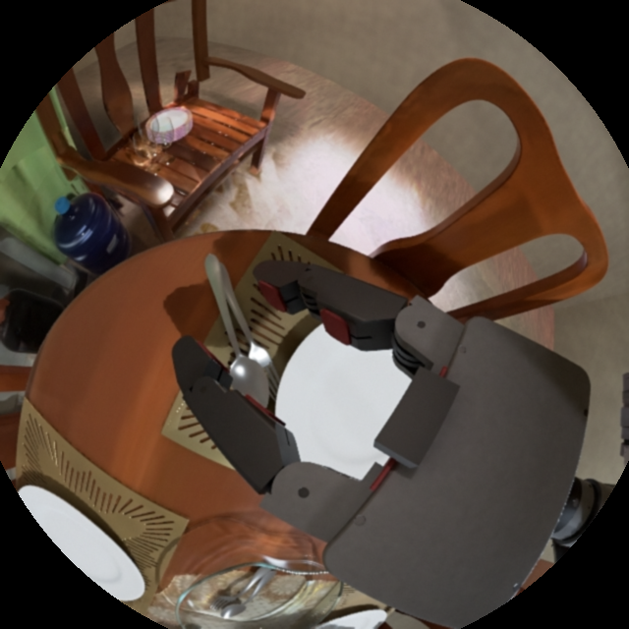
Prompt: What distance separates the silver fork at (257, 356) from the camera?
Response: Close to 27.0 centimeters.

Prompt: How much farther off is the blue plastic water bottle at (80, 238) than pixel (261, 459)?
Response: Roughly 41.0 centimeters farther from the camera.

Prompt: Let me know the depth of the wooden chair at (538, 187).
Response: That's 15.5 centimeters.

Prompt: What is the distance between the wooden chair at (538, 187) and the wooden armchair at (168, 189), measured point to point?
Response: Around 68.9 centimeters, point to point.

